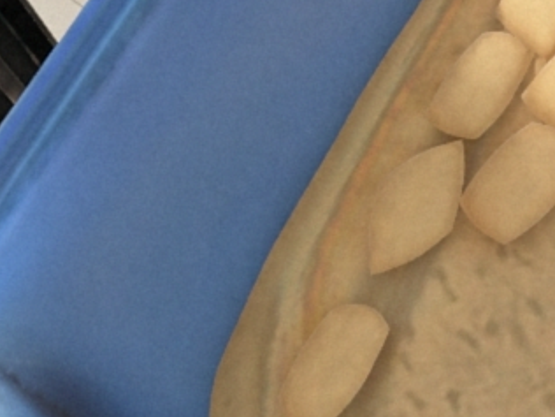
How far is the spot at (280,284) from where the picture was taken? (in m) Number only.
=> 0.221
What is the distance between the camera and the beige dough chunk at (469,102)? (in m) Number only.
=> 0.223
Range to the spot at (11,314)? (in m) Number only.
=> 0.157
